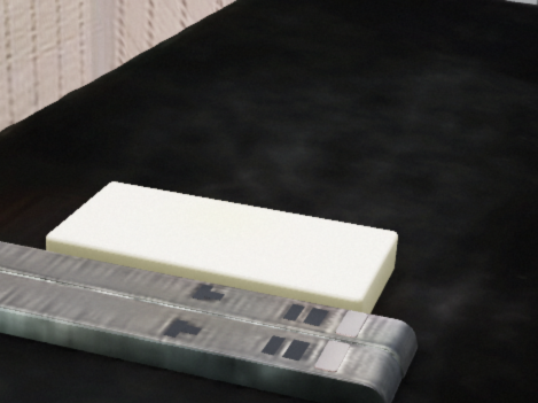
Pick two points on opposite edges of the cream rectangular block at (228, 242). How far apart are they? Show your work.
Actual size ≈ 15.5 cm
Endpoints: (73, 213), (390, 274)
Apparent size = √((390 − 73)² + (274 − 213)²) = 323 px
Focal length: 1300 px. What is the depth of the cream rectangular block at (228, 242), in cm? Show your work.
Depth = focal length × actual size / apparent size = 1300 × 15.5 / 323 = 62.4 cm
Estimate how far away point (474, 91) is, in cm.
90.0
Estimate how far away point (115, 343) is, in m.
0.538
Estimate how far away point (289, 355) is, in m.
0.523
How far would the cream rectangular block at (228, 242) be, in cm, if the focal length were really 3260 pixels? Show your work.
Depth = focal length × actual size / apparent size = 3260 × 15.5 / 323 = 156.4 cm
